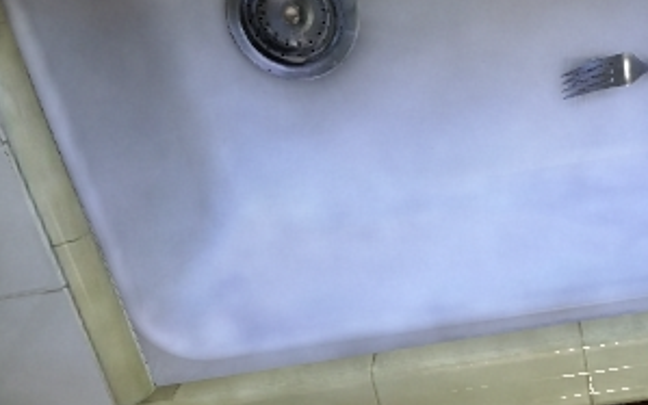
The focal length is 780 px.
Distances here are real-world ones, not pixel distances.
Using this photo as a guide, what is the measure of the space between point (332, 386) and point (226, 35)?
31.9cm

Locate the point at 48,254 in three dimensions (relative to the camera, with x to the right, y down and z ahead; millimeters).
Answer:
(-189, 37, 593)

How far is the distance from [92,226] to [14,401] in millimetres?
161

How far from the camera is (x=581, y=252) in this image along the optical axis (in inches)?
23.45

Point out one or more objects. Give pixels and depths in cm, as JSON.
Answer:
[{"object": "silver fork", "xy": [625, 72], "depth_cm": 63.6}, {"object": "sink drain strainer", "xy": [278, 16], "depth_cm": 70.1}]

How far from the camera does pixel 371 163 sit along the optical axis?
0.72 m

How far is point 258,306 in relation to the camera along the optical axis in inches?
26.00

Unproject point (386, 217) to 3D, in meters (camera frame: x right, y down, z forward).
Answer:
(0.059, 0.014, 0.720)

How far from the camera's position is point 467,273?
61.6 centimetres

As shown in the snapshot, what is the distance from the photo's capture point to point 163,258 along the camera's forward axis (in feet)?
2.19

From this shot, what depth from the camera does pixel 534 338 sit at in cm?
55.8

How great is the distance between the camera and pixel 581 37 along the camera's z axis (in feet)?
2.08

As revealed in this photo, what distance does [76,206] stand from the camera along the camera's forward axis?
0.59 meters

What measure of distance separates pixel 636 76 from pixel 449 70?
0.528 ft
